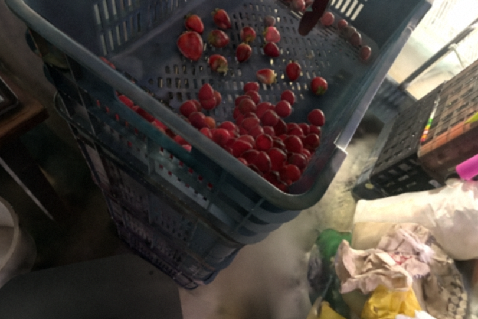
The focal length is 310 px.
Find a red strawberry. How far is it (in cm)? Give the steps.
Pixel: (195, 20)
Endpoints: (185, 15), (202, 33)
Size in pixels = √((202 - 185)² + (33 - 15)²) = 25 px
Actual size ≈ 4.4 cm
Distance = focal length · actual size / size in pixels = 310 · 4.4 / 25 = 54.6 cm
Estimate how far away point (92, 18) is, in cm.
41.8
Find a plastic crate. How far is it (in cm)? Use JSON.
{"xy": [189, 267], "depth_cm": 86.7}
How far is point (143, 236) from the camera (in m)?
0.922
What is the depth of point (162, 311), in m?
0.885
